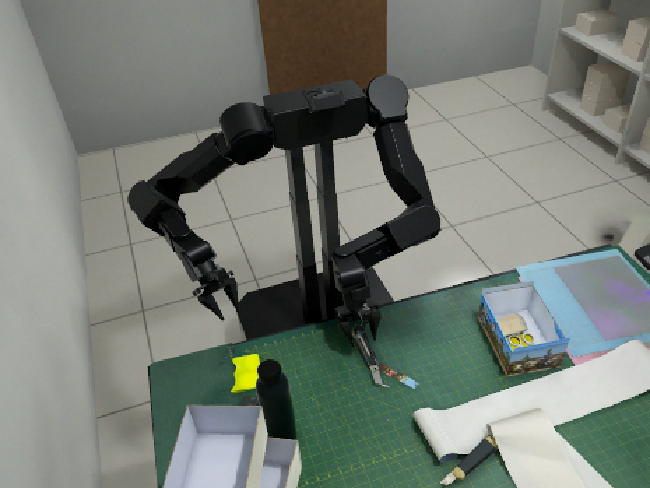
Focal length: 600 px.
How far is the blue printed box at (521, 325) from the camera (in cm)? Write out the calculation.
Real size ≈ 24.1 cm
Edge pixels: (502, 285), (544, 370)
Apparent size = √((544 - 502)² + (370 - 285)²) = 95 px
Depth = focal length · real size / apparent size = 600 · 24.1 / 95 = 152.2 cm
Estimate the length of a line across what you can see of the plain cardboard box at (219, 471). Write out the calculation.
Real size ≈ 15.8 cm
Edge pixels: (169, 463), (259, 478)
Apparent size = √((259 - 169)² + (478 - 463)²) = 91 px
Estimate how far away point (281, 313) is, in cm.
241.4
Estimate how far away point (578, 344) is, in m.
1.56
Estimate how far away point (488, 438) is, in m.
1.34
